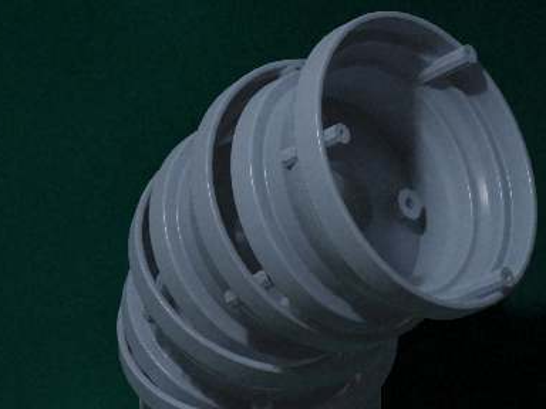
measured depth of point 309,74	441 millimetres
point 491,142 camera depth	476 millimetres
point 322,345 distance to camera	465 millimetres
